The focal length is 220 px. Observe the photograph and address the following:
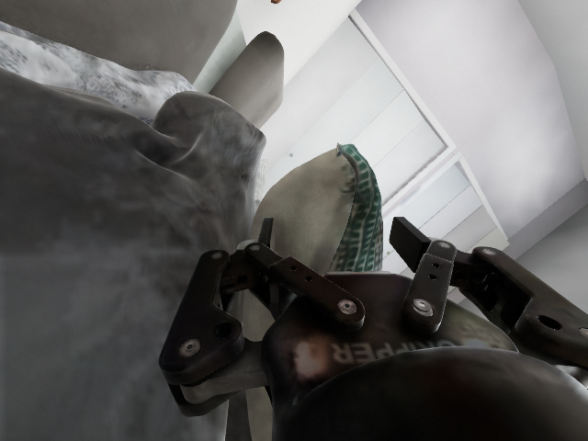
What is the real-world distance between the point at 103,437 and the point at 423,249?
0.178 meters

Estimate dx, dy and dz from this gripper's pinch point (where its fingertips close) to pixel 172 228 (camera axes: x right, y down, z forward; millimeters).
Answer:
(-125, 6, 2)

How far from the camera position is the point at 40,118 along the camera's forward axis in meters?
0.101

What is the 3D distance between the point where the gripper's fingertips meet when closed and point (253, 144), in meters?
0.194

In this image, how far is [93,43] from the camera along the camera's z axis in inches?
11.86

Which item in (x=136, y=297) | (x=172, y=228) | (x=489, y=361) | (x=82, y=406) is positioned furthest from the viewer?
(x=172, y=228)

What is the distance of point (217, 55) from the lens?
0.701m

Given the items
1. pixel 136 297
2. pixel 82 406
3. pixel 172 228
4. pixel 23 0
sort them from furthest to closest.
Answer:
pixel 23 0 > pixel 172 228 > pixel 136 297 > pixel 82 406

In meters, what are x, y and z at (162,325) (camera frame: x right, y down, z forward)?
(-0.084, 0.067, 0.140)

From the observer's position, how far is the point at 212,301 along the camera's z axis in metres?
0.082

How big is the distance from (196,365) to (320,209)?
0.101 meters

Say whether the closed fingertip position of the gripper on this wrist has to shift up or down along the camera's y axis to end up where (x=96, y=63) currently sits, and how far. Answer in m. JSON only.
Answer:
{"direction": "up", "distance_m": 0.184}

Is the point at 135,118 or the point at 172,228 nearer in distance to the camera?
the point at 135,118

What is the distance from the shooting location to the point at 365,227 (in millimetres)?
131

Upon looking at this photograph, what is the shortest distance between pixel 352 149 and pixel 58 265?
0.152m

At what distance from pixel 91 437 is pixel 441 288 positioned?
155mm

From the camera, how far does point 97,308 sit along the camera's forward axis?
0.353 feet

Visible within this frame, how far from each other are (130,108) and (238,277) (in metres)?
0.327

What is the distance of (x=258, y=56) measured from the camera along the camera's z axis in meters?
0.700

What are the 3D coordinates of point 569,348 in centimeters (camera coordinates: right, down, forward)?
(8.6, 4.0, 6.8)

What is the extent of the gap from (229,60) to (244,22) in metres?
0.272

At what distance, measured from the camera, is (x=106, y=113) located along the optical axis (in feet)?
0.441

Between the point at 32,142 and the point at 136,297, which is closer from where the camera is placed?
the point at 32,142

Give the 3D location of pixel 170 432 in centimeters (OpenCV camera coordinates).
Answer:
(-7.4, 12.6, 13.1)

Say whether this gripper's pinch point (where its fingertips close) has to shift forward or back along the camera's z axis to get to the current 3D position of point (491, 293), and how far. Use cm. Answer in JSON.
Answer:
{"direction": "back", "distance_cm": 6.2}

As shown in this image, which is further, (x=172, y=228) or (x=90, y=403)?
(x=172, y=228)

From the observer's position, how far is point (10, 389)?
74 millimetres
